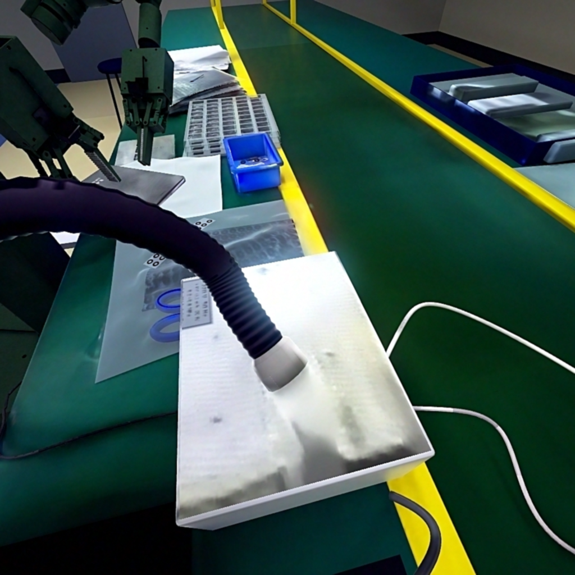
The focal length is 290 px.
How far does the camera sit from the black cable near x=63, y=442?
Somewhere near 29.0cm.

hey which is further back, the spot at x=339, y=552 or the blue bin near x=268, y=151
That would be the blue bin near x=268, y=151.

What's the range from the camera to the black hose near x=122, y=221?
Somewhere near 16.9cm.

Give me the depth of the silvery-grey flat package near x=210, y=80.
It's 92.0cm away.

